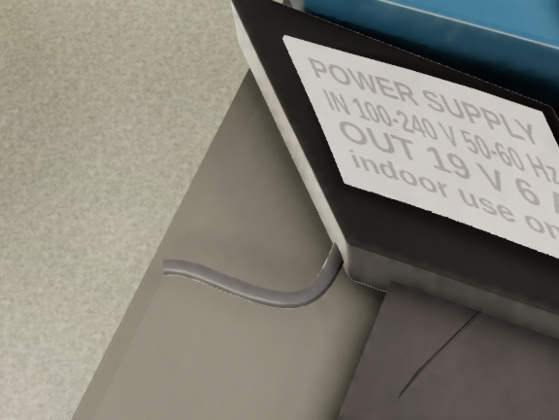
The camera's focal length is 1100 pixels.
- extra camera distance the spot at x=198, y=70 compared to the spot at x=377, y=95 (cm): 102
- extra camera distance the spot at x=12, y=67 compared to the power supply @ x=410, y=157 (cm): 105
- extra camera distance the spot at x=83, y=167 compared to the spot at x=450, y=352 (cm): 98
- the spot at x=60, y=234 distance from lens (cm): 135
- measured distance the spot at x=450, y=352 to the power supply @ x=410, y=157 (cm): 8
